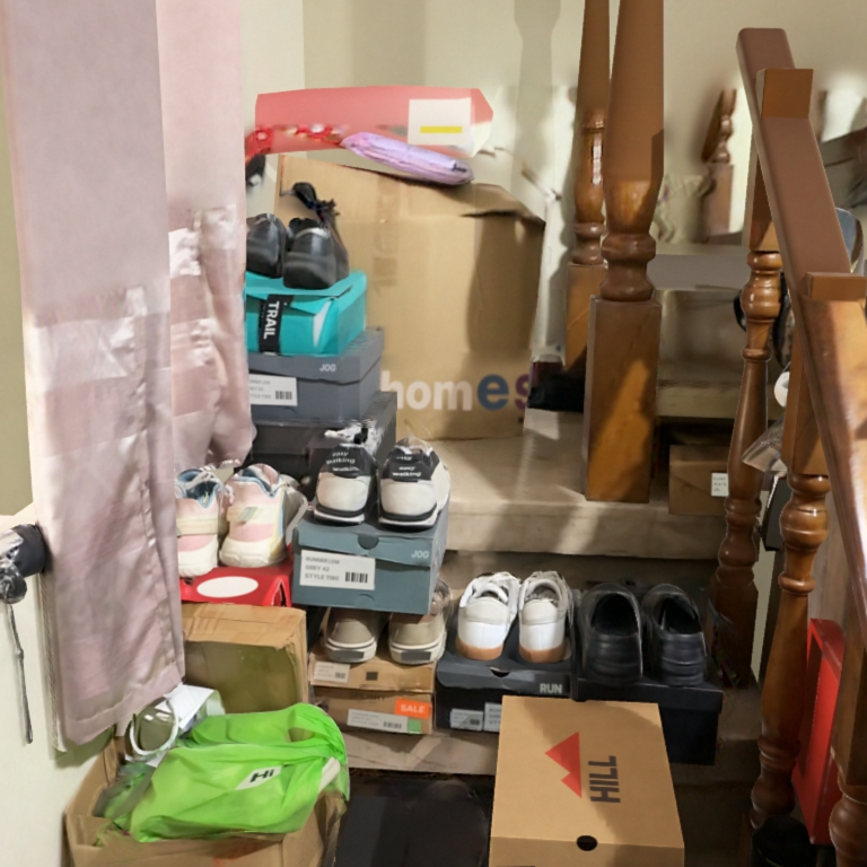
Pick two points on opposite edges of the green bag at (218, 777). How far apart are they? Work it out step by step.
Actual size ≈ 23.8 cm
Edge pixels: (145, 788), (347, 760)
Size in pixels = √((347 − 145)² + (788 − 760)²) = 204 px
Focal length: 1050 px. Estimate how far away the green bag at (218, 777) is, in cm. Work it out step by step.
Distance = focal length × actual size ÷ size in pixels = 1050 × 23.8 ÷ 204 = 122.5 cm
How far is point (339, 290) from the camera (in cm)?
176.2
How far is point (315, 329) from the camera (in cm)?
173.2
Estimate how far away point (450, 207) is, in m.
2.001
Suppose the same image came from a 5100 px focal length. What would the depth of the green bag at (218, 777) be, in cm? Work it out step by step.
Distance = focal length × actual size ÷ size in pixels = 5100 × 23.8 ÷ 204 = 595.0 cm
